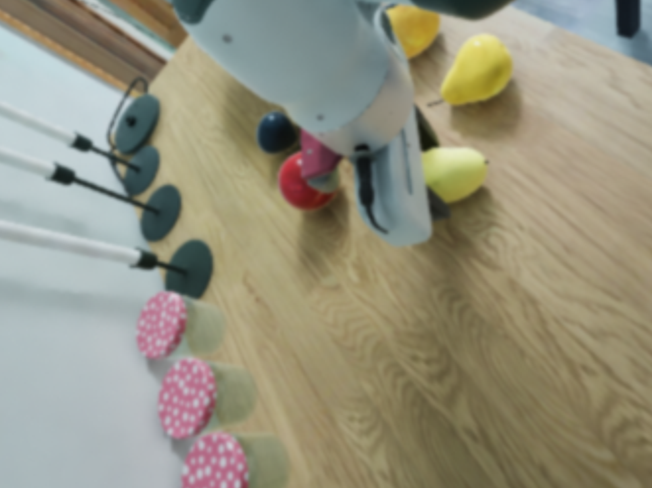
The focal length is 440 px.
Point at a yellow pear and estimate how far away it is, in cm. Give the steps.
Location: (493, 67)
Opposite edges: (453, 66), (498, 92)
Size in pixels = √((498 - 453)² + (92 - 66)²) = 52 px
Actual size ≈ 5.9 cm
Distance from the camera = focal length × actual size / size in pixels = 440 × 5.9 / 52 = 49.9 cm
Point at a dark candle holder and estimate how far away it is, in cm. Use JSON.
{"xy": [195, 256], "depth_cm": 71.0}
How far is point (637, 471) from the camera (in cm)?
34.7
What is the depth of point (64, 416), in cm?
44.5
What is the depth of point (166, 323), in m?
0.566
